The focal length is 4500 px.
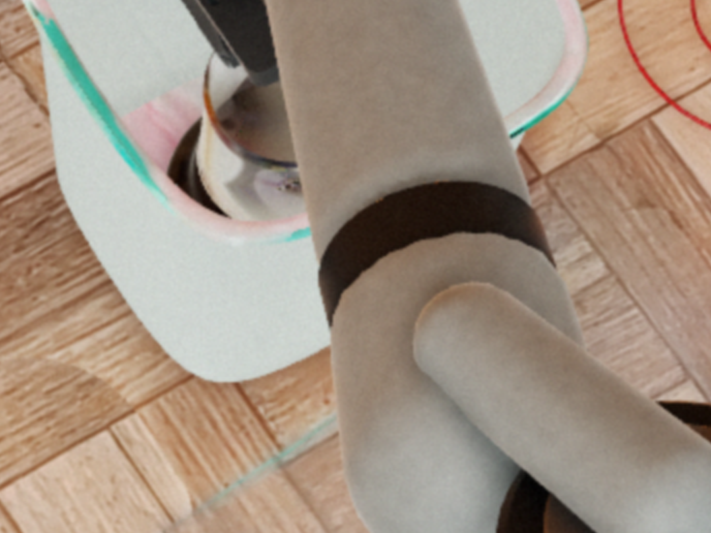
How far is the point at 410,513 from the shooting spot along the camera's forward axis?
1.162 metres

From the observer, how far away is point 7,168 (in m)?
1.709

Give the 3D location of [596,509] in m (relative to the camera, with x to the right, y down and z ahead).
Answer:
(0.060, 0.060, 1.114)

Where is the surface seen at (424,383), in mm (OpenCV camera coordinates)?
(18, 30, 1162)

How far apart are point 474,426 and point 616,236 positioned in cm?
57.1

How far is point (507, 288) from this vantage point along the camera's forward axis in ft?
3.885

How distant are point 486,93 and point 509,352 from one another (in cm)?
13.2

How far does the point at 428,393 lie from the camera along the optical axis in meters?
1.160

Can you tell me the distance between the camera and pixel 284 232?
4.964 ft

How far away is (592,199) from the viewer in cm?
172.4

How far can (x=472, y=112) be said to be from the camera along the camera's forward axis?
1238mm

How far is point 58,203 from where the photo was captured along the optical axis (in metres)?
1.704

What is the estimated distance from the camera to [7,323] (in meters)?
1.681

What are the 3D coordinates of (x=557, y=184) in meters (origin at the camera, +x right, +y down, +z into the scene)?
(0.077, -0.031, 1.726)
